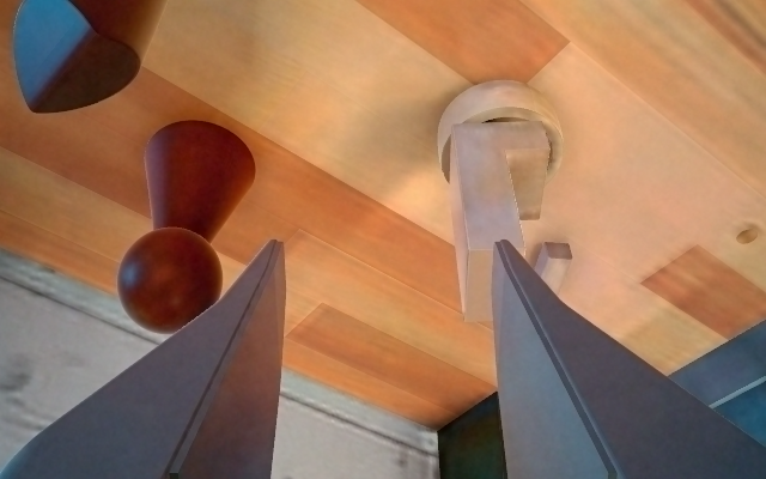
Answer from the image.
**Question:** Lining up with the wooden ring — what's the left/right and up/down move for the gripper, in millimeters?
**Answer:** right 46, then up 10

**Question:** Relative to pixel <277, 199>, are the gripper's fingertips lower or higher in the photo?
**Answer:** Lower

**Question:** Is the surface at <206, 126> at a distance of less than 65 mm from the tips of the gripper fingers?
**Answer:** No

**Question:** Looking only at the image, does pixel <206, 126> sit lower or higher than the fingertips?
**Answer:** Higher

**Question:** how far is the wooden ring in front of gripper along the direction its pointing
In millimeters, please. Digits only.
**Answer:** 97

